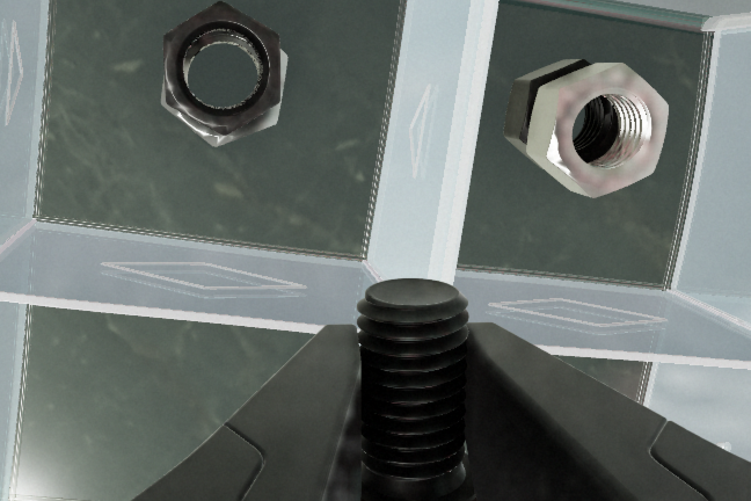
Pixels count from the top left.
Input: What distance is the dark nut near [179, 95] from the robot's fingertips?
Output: 6.7 cm
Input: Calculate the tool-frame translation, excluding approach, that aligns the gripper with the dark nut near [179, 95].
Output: Left 3.6 cm; up 2.5 cm
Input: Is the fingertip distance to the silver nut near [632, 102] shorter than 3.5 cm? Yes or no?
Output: No
